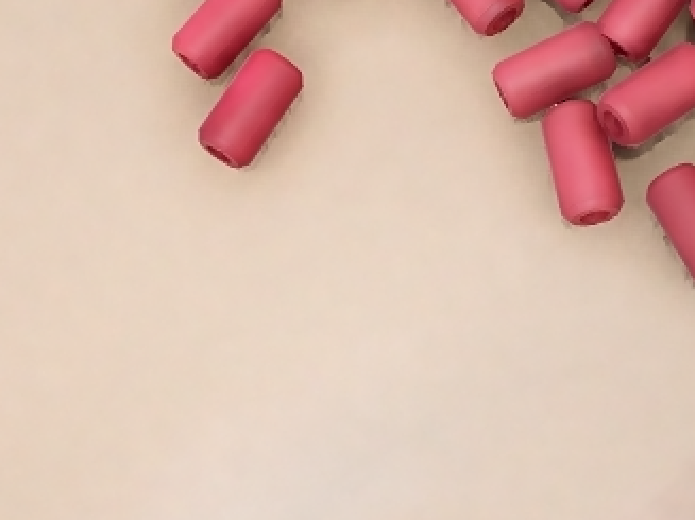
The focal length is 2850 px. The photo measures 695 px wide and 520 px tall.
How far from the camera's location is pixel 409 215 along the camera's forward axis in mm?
258

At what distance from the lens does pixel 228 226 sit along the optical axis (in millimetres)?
259

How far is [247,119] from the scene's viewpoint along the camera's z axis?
25.6 cm

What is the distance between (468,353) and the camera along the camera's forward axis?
0.830 ft

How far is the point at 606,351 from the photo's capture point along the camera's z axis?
0.825ft

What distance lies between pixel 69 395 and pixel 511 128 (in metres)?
0.047

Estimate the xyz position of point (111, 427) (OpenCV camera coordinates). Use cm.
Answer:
(-2.1, 1.5, 25.5)

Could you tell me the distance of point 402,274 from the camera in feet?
0.840

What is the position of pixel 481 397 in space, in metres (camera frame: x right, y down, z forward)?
(0.012, 0.012, 0.252)

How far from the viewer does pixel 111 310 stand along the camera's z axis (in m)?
0.258

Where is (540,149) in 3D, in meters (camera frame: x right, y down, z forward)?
(0.017, -0.010, 0.258)

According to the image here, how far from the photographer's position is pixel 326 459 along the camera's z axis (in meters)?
0.252

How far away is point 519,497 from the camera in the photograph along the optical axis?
0.815 ft
